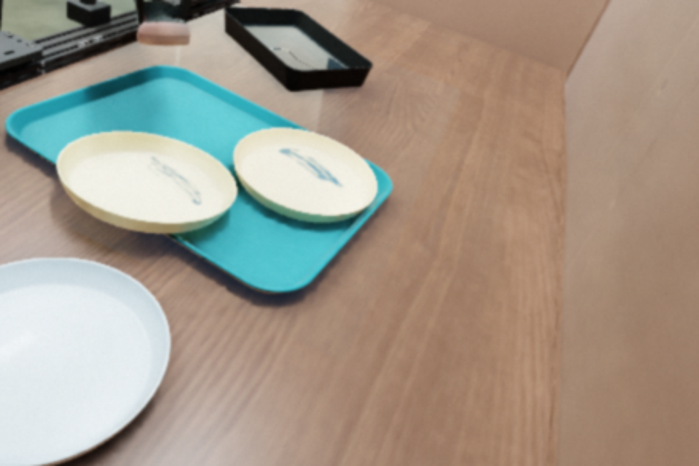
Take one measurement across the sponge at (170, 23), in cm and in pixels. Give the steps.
Physical size ≈ 4.5 cm
Edge pixels: (142, 22), (187, 25)
Size in the image = sqrt((187 - 142)^2 + (25 - 22)^2) = 45 px
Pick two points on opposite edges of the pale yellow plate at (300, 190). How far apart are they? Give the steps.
Physical size ≈ 18.1 cm
Edge pixels: (234, 152), (372, 198)
Size in the image = sqrt((372 - 234)^2 + (198 - 152)^2) = 145 px
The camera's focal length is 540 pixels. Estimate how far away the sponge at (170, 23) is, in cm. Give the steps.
Distance = focal length * physical size / size in the image = 540 * 4.5 / 45 = 54.0 cm
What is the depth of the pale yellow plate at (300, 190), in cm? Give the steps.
Distance = focal length * physical size / size in the image = 540 * 18.1 / 145 = 67.4 cm
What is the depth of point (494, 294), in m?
0.617
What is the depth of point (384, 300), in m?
0.565
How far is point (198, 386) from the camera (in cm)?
43.4
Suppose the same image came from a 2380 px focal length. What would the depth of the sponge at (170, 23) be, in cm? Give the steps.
Distance = focal length * physical size / size in the image = 2380 * 4.5 / 45 = 238.0 cm
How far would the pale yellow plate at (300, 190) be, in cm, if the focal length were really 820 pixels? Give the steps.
Distance = focal length * physical size / size in the image = 820 * 18.1 / 145 = 102.4 cm
